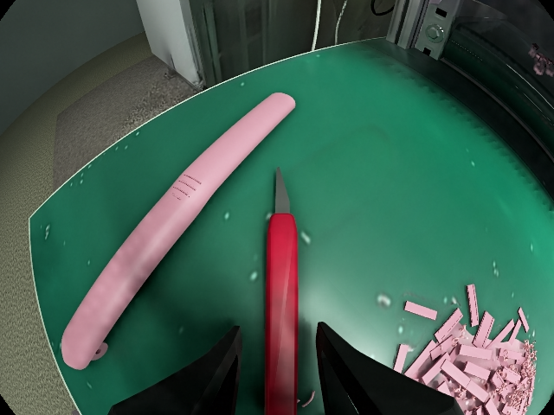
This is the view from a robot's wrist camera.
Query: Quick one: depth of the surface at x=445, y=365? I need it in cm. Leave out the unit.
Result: 8.8
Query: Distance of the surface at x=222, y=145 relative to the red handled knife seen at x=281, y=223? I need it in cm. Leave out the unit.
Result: 7.1
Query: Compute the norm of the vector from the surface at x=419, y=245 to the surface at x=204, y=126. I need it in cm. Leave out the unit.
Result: 19.5
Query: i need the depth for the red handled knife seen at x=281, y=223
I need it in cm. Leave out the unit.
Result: 13.4
